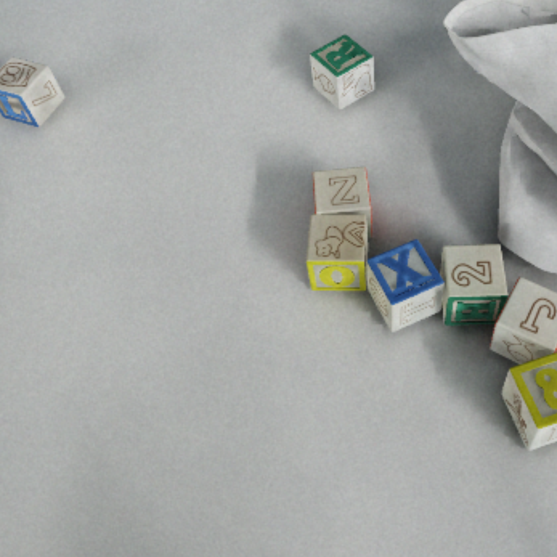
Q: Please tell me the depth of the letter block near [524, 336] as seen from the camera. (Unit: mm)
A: 324 millimeters
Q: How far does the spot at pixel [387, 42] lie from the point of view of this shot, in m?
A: 0.482 meters
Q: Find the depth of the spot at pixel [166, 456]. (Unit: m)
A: 0.353 meters
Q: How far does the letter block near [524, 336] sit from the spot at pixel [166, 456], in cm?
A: 17.8 centimeters
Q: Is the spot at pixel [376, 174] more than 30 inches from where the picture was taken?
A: no
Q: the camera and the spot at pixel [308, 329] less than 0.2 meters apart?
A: no
